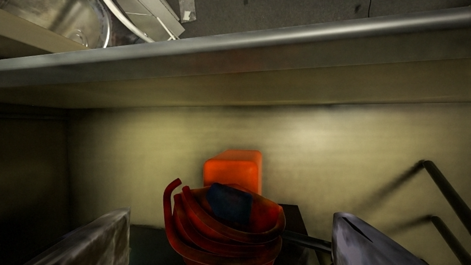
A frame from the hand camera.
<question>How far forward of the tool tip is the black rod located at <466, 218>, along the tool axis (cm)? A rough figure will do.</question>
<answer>5 centimetres along the approach axis.</answer>
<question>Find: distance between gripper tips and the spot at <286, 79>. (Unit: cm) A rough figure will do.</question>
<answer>My estimate: 9 centimetres.</answer>
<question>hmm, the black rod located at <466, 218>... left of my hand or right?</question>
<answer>Right!</answer>
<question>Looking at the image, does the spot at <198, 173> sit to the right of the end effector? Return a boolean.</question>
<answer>False</answer>
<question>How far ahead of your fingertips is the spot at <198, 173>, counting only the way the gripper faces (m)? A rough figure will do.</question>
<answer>Roughly 0.19 metres ahead of the tips.</answer>
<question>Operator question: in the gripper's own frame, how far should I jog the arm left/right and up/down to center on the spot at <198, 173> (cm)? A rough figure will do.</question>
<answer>Shift 6 centimetres left and 2 centimetres down.</answer>
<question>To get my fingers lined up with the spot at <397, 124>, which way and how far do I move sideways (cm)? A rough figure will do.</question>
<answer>For the spot at <397, 124>: 21 centimetres right.</answer>
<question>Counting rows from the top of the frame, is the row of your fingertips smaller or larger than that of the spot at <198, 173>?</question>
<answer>The row number is larger for the fingertips.</answer>
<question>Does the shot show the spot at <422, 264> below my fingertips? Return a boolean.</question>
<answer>True.</answer>
